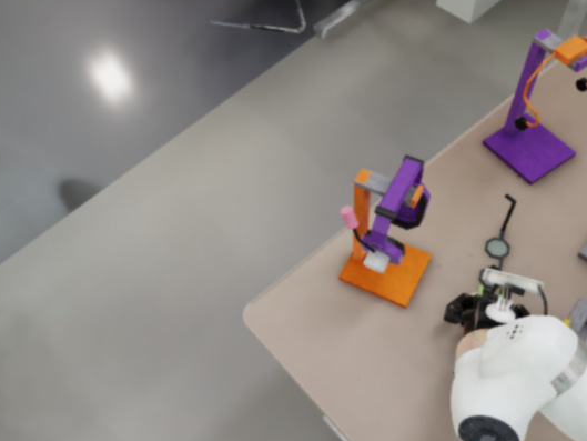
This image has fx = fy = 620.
more distant of the headset at column 378, row 243 / the spectacles at column 498, row 247: the spectacles
proximity winner the neckband at column 580, row 48 vs pixel column 547, row 86: the neckband at column 580, row 48
camera depth of pixel column 364, row 182: 35.1 inches
pixel column 435, row 338 depth estimate: 39.7 inches
pixel column 334, row 293 depth (from camera): 41.9 inches
the headset at column 378, row 243 ↔ the neckband at column 580, row 48 distance: 17.5 inches
